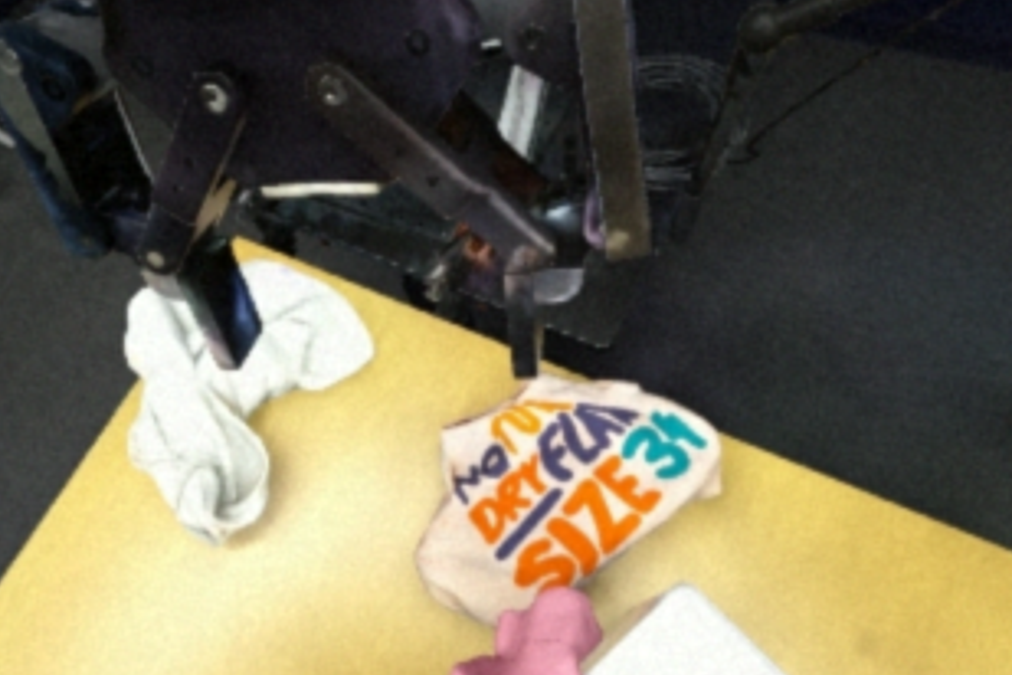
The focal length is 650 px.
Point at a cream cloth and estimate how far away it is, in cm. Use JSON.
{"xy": [637, 463], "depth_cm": 54.6}
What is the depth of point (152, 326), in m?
0.71
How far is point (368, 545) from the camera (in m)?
0.61
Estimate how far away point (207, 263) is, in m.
0.19
